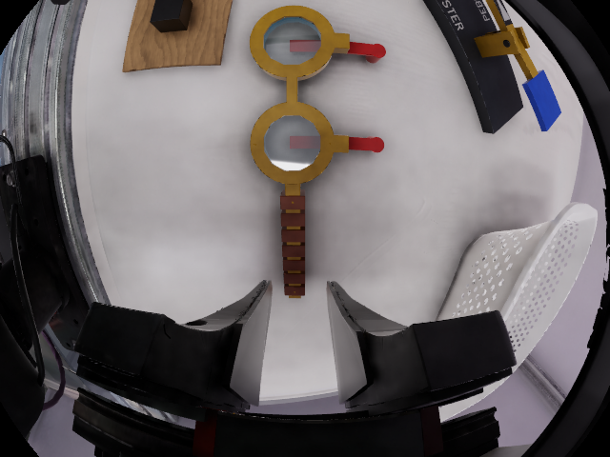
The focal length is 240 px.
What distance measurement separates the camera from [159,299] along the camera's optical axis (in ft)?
0.557

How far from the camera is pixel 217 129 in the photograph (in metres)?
0.132

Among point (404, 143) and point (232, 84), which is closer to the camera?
point (232, 84)

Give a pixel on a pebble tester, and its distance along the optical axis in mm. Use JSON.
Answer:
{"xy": [487, 48], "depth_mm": 113}

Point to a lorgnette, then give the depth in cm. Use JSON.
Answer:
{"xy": [289, 209], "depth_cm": 14.6}

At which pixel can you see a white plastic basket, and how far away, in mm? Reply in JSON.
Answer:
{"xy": [515, 276], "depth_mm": 127}

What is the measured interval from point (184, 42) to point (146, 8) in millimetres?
45

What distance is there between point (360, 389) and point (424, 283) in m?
0.190

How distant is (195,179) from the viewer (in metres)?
0.141

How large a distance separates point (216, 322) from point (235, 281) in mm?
107

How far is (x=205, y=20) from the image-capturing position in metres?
0.098

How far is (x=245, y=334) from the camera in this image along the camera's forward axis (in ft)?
0.250

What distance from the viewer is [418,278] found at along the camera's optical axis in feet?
0.711

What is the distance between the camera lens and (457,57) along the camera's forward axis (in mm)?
132

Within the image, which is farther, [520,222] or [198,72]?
[520,222]

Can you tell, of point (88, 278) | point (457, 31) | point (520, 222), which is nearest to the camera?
point (457, 31)

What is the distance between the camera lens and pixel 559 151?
0.204m

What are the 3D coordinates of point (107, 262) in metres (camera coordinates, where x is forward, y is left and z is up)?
(0.147, 0.159, -0.027)

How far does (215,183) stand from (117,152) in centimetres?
7.5

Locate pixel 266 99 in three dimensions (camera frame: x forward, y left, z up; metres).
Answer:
(0.131, 0.023, 0.078)
